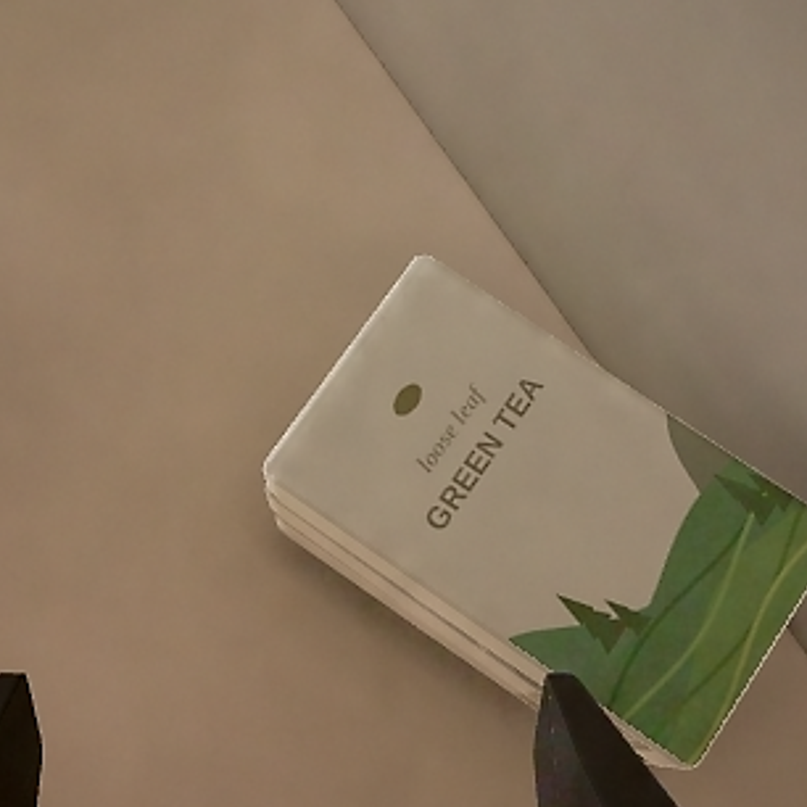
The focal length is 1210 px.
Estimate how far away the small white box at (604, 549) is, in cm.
22.9
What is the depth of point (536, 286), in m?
0.321
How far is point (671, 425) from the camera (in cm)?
23.5
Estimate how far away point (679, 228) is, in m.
0.239
